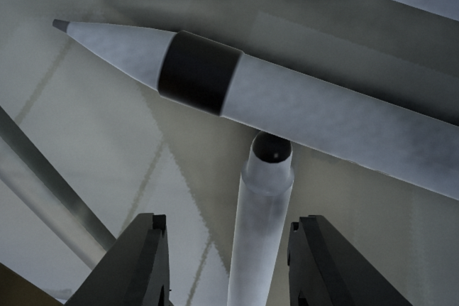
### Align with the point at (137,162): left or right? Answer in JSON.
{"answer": "left"}

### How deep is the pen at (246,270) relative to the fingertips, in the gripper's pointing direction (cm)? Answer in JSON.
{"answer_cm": 1.1}

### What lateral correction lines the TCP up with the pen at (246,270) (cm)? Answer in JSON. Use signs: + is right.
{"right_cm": 0.4}

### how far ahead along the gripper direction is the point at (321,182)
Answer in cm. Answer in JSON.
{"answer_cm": 0.9}

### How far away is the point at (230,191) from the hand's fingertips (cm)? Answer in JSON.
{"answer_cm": 1.8}

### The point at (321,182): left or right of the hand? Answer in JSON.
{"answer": "right"}

